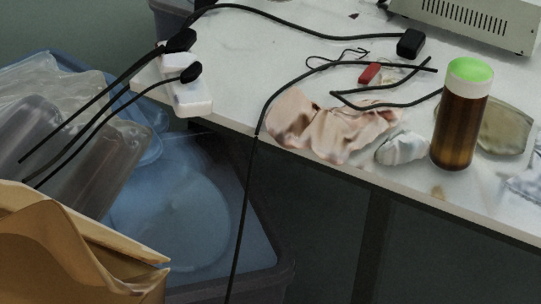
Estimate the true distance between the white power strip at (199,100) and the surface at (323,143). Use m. The estimated distance from the surface at (323,143) to the white power strip at (199,100) is 0.22 metres.
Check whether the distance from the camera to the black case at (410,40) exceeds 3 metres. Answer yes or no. no
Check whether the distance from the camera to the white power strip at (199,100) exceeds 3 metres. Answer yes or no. no
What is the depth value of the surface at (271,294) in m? The range from the camera to the surface at (271,294) is 2.47 metres.
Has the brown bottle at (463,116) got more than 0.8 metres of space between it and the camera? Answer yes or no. yes
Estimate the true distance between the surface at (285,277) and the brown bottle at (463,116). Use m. As the crow flies, the surface at (285,277) to the brown bottle at (463,116) is 0.71 metres.
